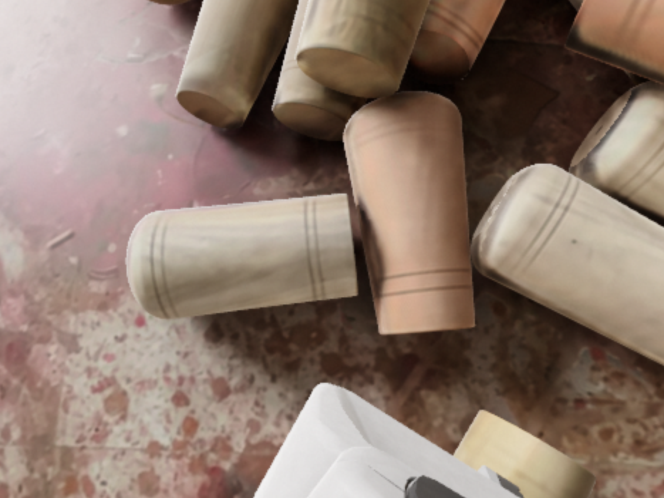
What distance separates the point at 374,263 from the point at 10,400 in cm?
26.1

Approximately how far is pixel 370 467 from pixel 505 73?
1.008 ft

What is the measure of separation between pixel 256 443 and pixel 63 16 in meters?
0.368

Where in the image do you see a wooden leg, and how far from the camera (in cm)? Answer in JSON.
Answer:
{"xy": [414, 261], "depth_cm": 24.1}

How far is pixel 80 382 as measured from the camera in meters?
0.297

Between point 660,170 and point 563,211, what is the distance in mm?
52

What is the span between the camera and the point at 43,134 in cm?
34.5

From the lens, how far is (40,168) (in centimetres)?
33.8

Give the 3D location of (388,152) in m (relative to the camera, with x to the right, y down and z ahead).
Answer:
(0.029, -0.050, 0.248)

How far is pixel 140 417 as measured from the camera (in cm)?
28.8

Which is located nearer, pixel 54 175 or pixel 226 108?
pixel 226 108

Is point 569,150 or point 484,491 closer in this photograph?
point 484,491

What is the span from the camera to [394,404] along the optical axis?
277 mm

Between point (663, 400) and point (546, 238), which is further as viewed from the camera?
point (663, 400)

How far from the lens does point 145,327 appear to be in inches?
11.86

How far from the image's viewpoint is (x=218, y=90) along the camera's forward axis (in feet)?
0.942

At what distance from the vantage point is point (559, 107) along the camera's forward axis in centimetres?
31.1

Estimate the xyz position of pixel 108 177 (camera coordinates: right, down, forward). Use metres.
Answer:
(-0.165, -0.053, 0.330)
